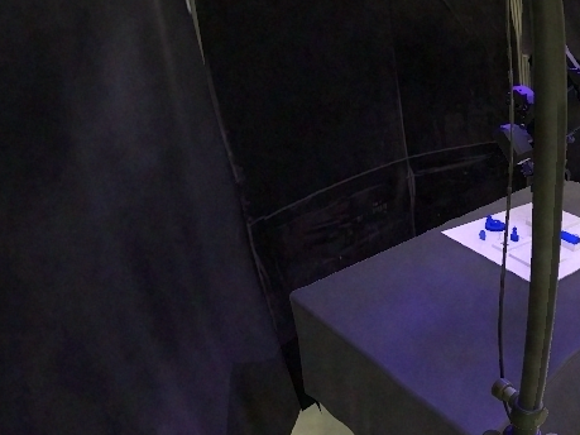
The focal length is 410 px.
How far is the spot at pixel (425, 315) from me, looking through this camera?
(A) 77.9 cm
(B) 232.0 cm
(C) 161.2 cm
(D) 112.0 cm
(A)
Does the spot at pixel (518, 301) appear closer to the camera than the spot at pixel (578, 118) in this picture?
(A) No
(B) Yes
(A)
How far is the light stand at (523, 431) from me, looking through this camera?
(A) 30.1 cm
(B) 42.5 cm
(A)
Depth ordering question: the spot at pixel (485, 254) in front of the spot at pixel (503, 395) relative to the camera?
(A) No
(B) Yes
(A)
